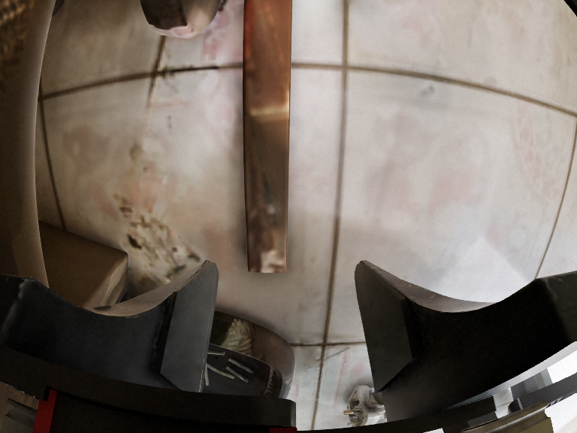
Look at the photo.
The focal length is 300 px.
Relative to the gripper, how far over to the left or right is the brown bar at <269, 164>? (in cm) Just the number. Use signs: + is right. -1.1
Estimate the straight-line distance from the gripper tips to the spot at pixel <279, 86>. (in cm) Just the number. 13.3
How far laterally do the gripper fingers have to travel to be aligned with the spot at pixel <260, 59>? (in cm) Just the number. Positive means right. -1.6
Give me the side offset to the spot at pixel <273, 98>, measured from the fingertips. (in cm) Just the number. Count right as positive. -0.7
